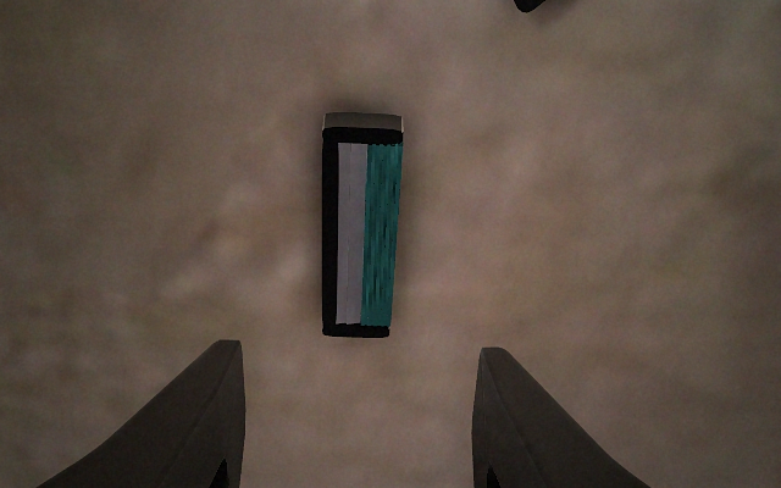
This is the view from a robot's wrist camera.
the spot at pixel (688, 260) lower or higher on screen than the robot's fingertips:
higher
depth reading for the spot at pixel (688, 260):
144mm
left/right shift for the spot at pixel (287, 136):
10mm to the left
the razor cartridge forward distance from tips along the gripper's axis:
27mm
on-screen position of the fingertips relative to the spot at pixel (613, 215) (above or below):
below
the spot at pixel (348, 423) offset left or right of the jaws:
4mm to the left
